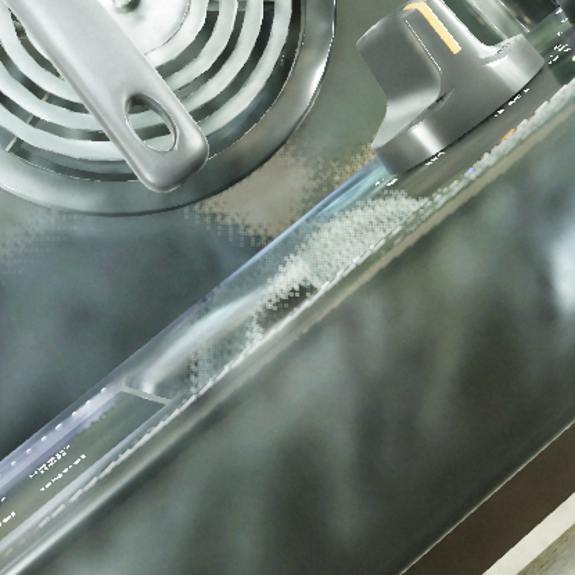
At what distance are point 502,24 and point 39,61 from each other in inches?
8.03

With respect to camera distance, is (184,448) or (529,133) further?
(529,133)

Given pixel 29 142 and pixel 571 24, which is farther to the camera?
pixel 29 142

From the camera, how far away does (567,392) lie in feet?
1.279

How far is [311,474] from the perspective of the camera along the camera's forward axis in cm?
37.7

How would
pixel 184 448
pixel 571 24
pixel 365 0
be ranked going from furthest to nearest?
pixel 365 0, pixel 571 24, pixel 184 448

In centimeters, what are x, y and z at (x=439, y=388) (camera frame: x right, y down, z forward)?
(3.5, 2.3, 38.4)

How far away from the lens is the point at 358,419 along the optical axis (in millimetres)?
380

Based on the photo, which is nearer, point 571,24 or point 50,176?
point 571,24

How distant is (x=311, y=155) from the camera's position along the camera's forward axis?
0.696 m

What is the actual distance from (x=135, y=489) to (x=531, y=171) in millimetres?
120

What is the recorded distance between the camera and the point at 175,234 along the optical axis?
68.4 cm

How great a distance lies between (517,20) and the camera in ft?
2.312

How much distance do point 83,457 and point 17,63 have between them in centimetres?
30.0

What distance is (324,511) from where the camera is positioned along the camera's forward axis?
376 mm

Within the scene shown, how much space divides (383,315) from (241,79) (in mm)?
360

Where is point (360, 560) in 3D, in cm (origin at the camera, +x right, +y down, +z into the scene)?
(1.7, 6.2, 37.7)

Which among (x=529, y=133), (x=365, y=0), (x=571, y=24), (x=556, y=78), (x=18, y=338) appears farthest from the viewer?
(x=365, y=0)

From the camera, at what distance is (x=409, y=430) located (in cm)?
38.2

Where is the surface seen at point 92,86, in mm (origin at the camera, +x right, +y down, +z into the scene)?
(-70, -72, 587)

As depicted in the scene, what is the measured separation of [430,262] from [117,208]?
1.024ft

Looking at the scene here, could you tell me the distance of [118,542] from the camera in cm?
36.7
